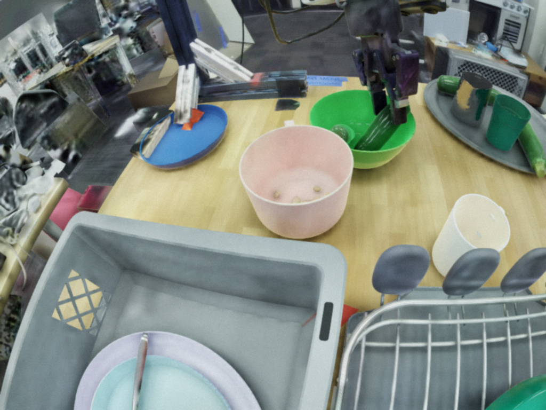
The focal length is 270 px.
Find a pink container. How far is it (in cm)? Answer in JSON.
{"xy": [311, 147], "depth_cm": 35.0}
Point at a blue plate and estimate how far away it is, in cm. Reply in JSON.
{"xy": [208, 133], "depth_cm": 49.9}
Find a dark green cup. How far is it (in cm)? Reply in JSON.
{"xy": [508, 123], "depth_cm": 31.7}
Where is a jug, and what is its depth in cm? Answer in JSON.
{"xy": [467, 111], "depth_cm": 39.7}
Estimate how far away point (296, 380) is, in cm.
22.5
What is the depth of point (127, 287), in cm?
31.6
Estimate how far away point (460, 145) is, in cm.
38.9
